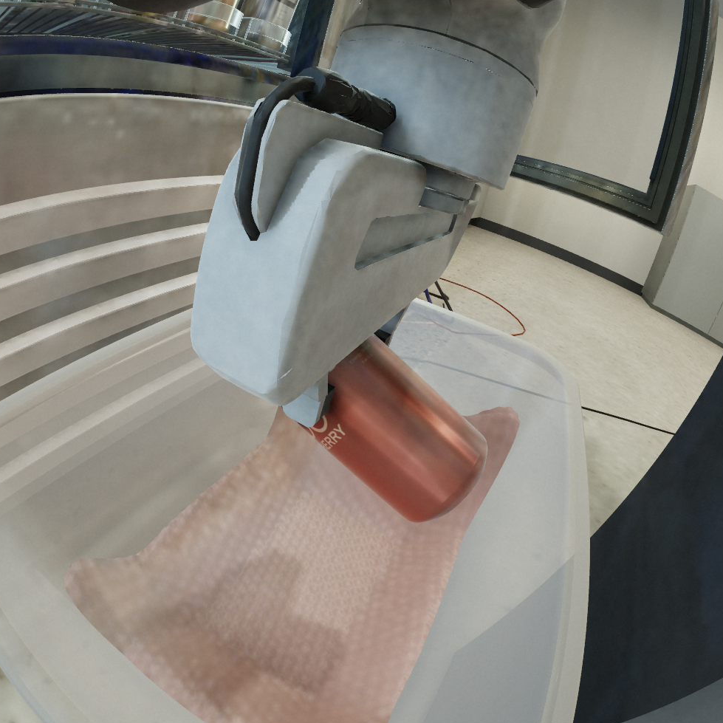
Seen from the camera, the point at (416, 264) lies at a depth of 172 mm.
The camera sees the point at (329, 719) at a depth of 207 mm.
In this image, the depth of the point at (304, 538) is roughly 403 mm.
